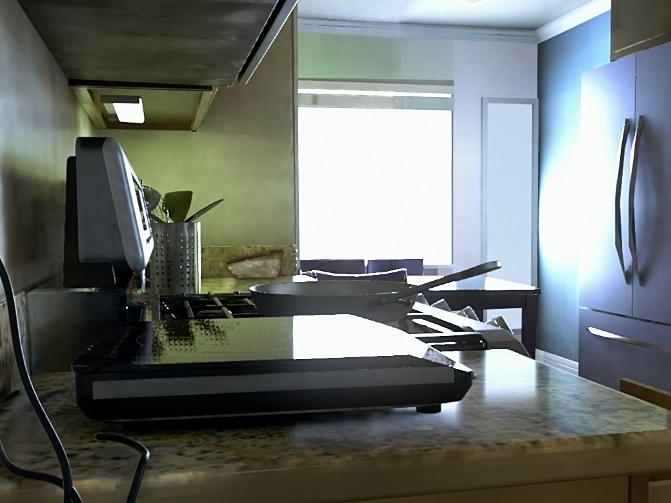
Prompt: camera to the metal utensil holder at (184, 229) distance pls
[meters]
Response: 1.78 m

Prompt: How far away from the viewer does the spot at (37, 203) sit (meters)?
Response: 1.19 m

Prompt: distance between the silver frying pan at (281, 303) and the black electric appliance at (152, 360) (meters)?
Response: 0.43 m

Prompt: How far does the black electric appliance at (152, 360) lie from the point of view of this shot (meters)?
Response: 0.64 m

Prompt: Tell me the distance from the camera to the silver frying pan at (281, 303). [meters]
Response: 1.07 m

Prompt: Of the two, the spot at (244, 37) and the plastic bag at (268, 262), which is closest to the camera?
Response: the spot at (244, 37)

Prompt: Depth of the spot at (285, 183) from the viewer (meters)?
Response: 2.52 m

Prompt: How far back from the lens is the spot at (165, 126) (meters)?
Response: 2.41 m

